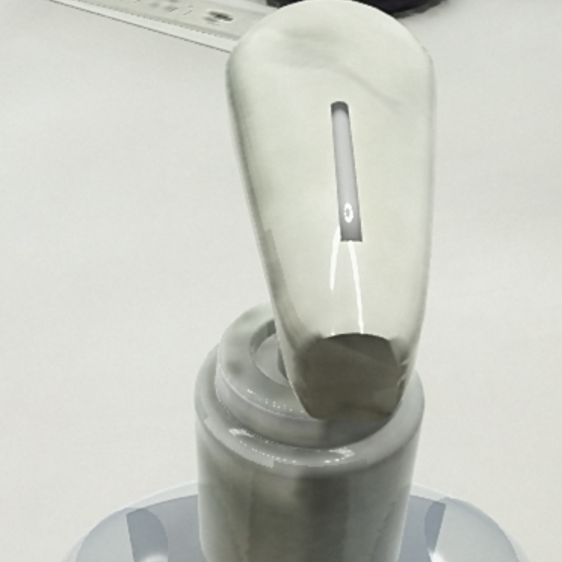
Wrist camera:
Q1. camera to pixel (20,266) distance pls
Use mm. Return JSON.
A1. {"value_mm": 344}

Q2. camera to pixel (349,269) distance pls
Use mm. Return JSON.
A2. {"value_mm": 48}

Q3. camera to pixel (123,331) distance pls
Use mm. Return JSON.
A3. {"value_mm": 312}

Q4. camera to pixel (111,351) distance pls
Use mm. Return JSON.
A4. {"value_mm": 303}

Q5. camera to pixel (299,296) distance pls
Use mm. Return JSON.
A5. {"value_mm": 48}

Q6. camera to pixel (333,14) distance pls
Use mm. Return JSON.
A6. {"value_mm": 76}

